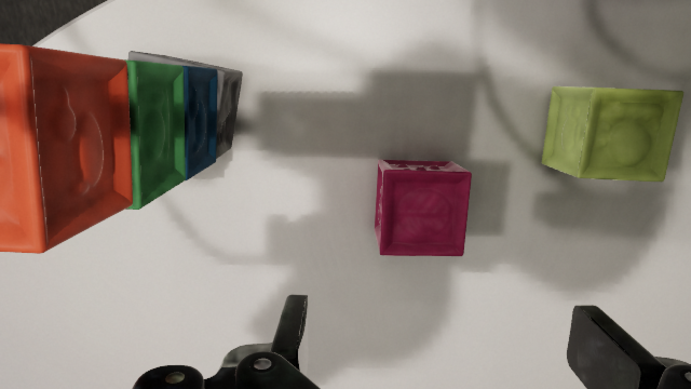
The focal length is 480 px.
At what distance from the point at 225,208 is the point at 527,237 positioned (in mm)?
223

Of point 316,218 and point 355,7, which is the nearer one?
point 355,7

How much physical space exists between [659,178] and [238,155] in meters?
0.270

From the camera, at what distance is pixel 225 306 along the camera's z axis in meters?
0.363

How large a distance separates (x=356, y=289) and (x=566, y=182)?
0.172 metres

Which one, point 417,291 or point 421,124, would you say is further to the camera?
point 417,291

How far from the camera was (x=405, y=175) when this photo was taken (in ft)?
0.942

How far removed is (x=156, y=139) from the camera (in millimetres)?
193

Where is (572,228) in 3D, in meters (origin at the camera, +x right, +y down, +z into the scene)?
(0.168, 0.025, 0.353)

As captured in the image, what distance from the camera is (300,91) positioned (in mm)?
326

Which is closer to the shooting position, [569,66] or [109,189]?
[109,189]

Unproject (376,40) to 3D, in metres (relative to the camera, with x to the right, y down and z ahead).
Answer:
(0.021, -0.103, 0.319)

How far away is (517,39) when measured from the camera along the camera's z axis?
320 mm

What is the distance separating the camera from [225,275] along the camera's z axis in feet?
1.171

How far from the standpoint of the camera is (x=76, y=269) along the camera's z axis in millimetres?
354

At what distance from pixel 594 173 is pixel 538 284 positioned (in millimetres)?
110

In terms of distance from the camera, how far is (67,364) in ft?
1.223
